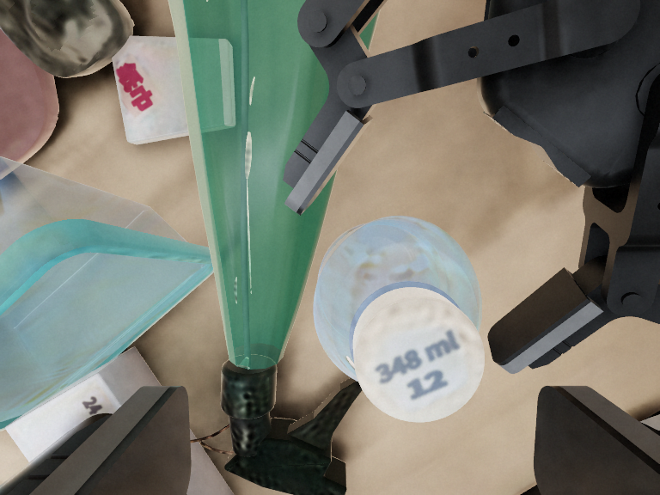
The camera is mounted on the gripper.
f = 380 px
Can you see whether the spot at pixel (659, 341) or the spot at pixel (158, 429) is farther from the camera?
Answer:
the spot at pixel (659, 341)
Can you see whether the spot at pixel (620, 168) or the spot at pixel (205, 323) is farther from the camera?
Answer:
the spot at pixel (205, 323)
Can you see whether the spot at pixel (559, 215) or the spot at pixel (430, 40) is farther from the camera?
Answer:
the spot at pixel (559, 215)
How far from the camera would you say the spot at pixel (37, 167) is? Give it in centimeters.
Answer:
about 21.5 cm
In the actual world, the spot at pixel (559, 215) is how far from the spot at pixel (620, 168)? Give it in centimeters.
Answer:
about 12.3 cm
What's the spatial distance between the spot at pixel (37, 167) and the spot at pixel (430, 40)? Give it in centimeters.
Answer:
about 22.3 cm
